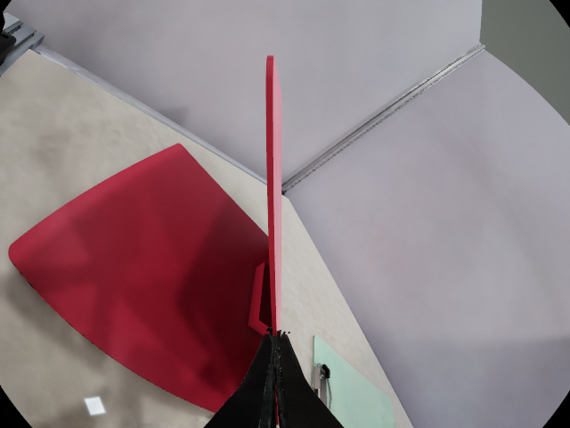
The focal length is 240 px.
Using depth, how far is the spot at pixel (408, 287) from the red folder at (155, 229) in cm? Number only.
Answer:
58.1
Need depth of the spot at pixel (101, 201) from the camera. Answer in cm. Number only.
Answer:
16.6
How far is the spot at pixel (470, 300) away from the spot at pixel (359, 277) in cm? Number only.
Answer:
31.3
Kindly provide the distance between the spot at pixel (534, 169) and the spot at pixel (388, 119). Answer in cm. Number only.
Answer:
48.8
